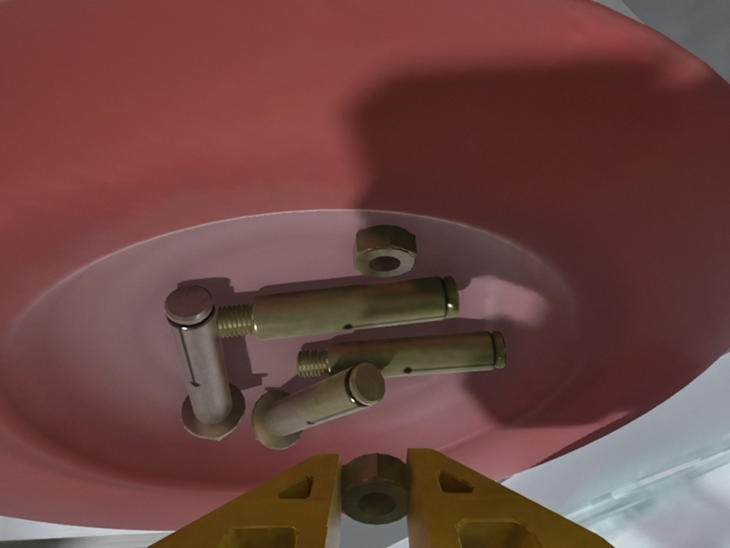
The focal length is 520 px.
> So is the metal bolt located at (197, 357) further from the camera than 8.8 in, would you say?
No.
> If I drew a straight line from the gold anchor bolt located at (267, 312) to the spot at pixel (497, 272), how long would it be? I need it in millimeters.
Somewhere around 58 mm.
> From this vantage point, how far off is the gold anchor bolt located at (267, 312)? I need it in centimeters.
Close to 12.5 cm.
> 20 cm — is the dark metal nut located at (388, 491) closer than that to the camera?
Yes.
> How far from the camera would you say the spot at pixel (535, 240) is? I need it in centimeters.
Close to 9.5 cm.
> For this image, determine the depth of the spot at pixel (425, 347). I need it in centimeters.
I'd say 14.9 cm.
